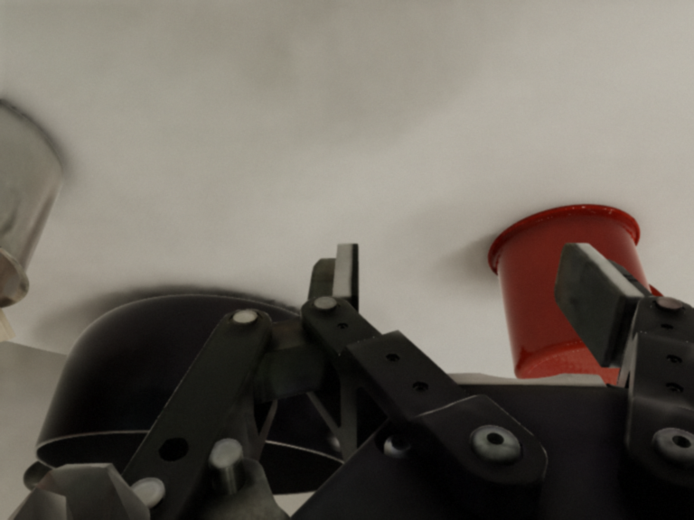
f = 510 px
* **Up/down (gripper camera) from the gripper axis to the spot at (x=396, y=301):** down
* **Up/down (gripper camera) from the gripper axis to the spot at (x=71, y=26):** up
* **required lateral move for the spot at (x=71, y=26):** left
* **end effector approach offset of the spot at (x=71, y=26):** 6.4 cm
* **the spot at (x=622, y=213) distance from fingertips:** 17.0 cm
